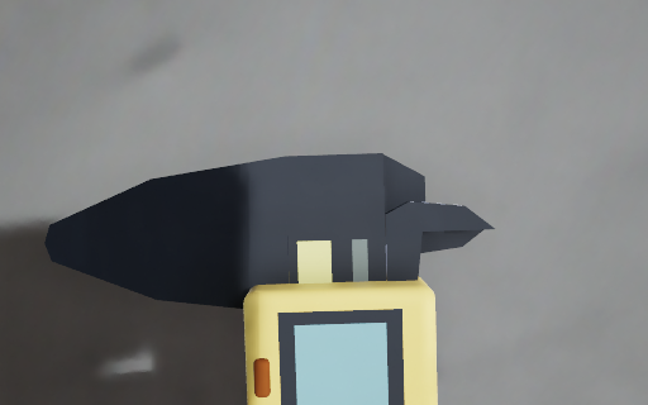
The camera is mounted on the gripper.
**Question:** Measure point x=410, y=252 to the yellow digital caliper at x=162, y=237, straight line. (in mm) Just the number.
**Answer:** 41

**Question:** Please report the distance between the lens and point x=201, y=271. (in mm) Just the number.
**Answer:** 84

**Question:** From where this photo was taken, how far away is point x=168, y=287, in mm? Just the number.
**Answer:** 84

**Question:** I'd like the distance from the camera to the yellow digital caliper at x=162, y=237. (in mm) Just the number.
**Answer:** 84

